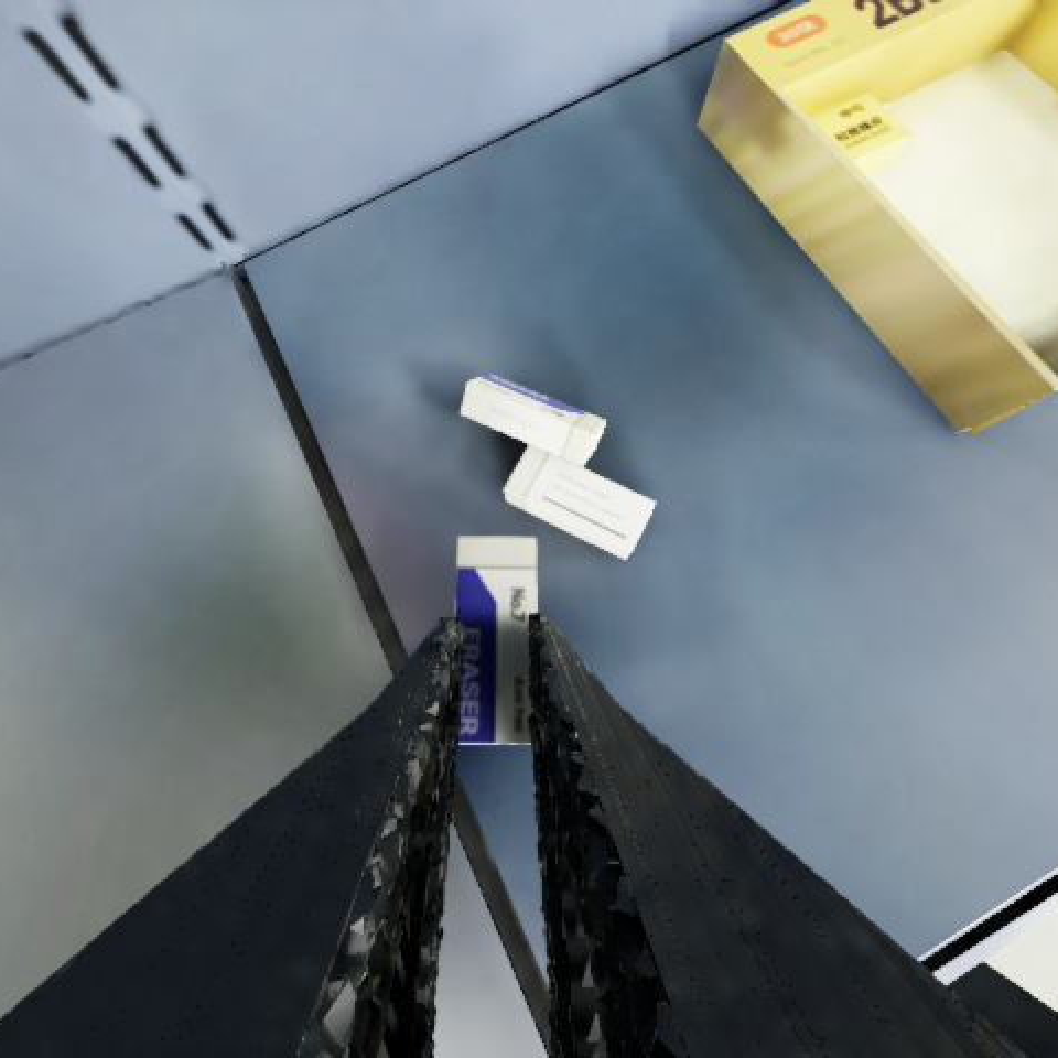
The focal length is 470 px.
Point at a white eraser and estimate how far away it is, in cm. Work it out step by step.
Location: (530, 417)
Edges: (465, 388), (597, 444)
Size in pixels = sqrt((597 - 465)^2 + (444 - 388)^2) = 143 px
Actual size: about 4.3 cm
Depth = focal length * actual size / size in pixels = 470 * 4.3 / 143 = 14.1 cm
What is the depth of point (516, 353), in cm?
16.5
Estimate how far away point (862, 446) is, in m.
0.148
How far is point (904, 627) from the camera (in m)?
0.133
